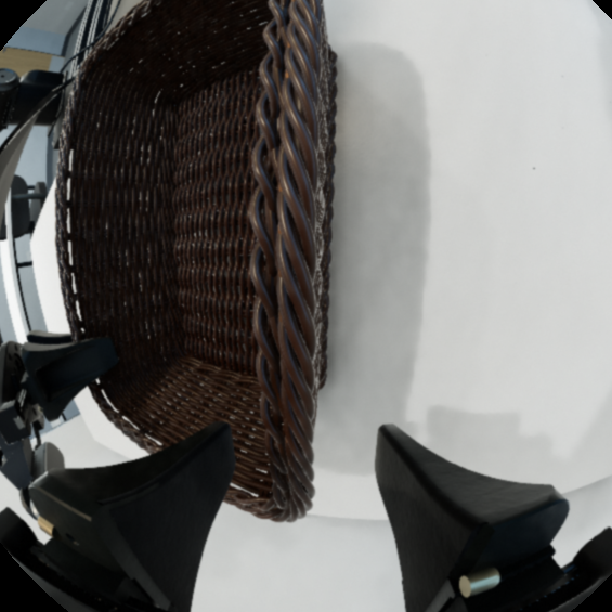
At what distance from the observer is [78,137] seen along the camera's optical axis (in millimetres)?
125

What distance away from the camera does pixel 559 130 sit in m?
0.085

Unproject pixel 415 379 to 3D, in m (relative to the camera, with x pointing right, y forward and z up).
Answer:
(0.067, 0.158, -0.046)

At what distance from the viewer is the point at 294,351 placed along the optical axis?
0.076 meters

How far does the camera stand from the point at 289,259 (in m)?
0.069

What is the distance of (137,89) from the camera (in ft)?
0.467

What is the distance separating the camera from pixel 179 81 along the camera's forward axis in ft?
0.487

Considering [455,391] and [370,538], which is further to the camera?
[370,538]

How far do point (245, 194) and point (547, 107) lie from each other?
0.194 metres

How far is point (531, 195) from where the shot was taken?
105mm

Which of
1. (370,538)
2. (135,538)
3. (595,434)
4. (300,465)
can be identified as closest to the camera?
(135,538)

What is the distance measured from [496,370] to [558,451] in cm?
10.1

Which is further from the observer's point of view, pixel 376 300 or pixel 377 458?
pixel 376 300

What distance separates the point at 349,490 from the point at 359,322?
6.22 inches

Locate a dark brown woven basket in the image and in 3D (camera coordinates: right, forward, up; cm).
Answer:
[296, 99], at (-0.3, 5.8, 5.3)

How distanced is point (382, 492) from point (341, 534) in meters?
0.230

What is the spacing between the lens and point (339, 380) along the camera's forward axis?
0.180 meters

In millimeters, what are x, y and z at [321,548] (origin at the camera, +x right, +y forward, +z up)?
(12, 211, -253)
